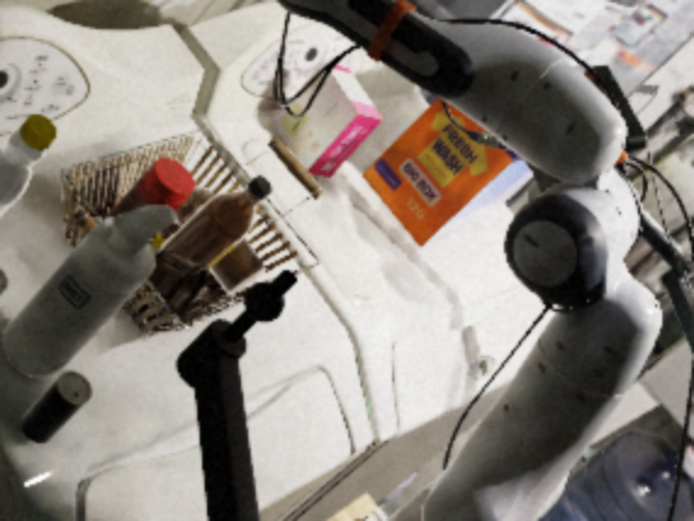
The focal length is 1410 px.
camera-to-spray bottle at <74, 286> distance ... 5 ft
range to the brown wire basket at <79, 220> ... 5 ft
the spot at pixel <412, 434> depth estimate ... 7 ft
farther one between the spot at pixel <478, 283> and the spot at pixel <54, 35> ... the spot at pixel <478, 283>
the spot at pixel <551, 25> camera range ... 9 ft
